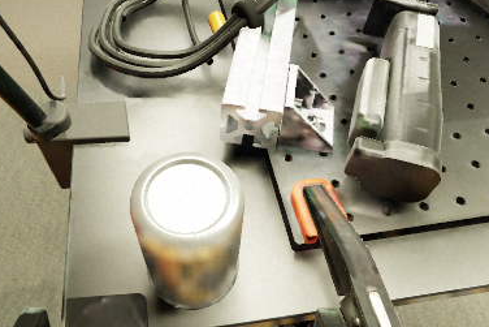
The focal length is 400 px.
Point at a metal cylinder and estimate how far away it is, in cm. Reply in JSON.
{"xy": [195, 253], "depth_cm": 16.8}
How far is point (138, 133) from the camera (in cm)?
30.7
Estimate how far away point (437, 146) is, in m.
0.235
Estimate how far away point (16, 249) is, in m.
1.214
